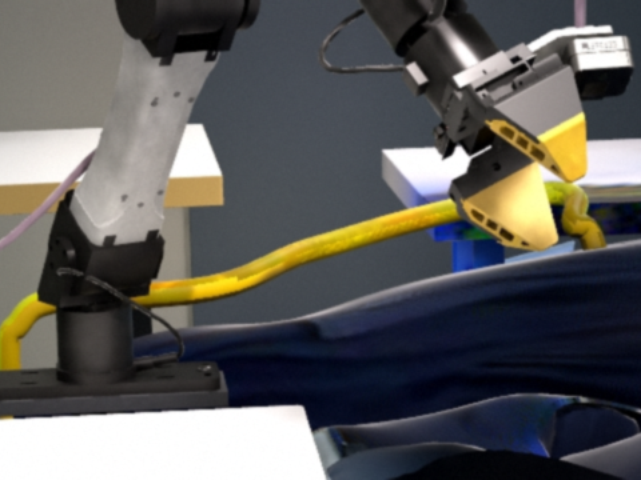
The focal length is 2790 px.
[INFO] straight-line distance the surface at <70, 279> to the surface at <159, 178> (m): 0.12
[INFO] estimated depth of the surface at <70, 279> (m): 2.21
[INFO] range to the surface at <553, 88> (m): 1.73
